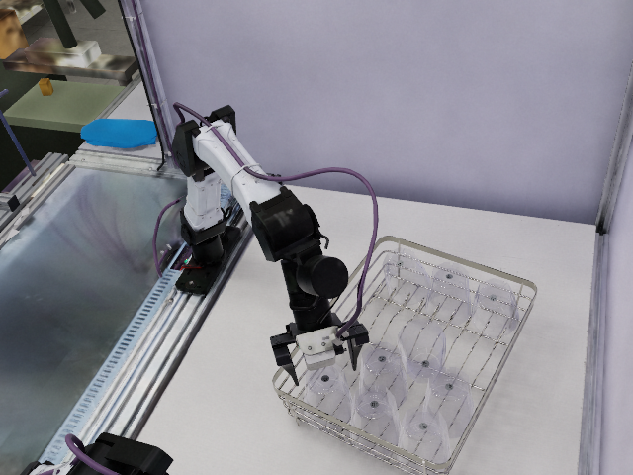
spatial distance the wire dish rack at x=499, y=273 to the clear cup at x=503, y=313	10 centimetres
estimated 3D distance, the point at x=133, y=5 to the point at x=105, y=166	48 centimetres
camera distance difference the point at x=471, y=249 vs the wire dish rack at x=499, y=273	21 centimetres
